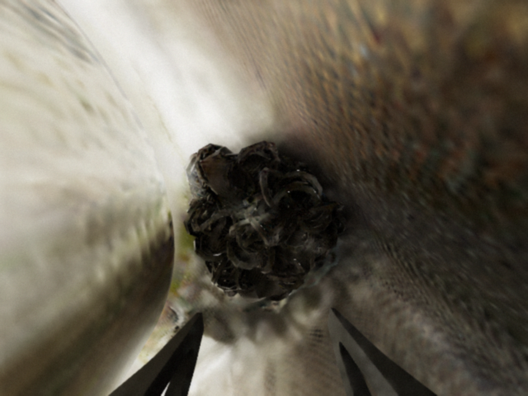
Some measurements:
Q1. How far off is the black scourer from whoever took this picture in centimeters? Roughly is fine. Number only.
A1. 11

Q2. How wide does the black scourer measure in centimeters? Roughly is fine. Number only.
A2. 11

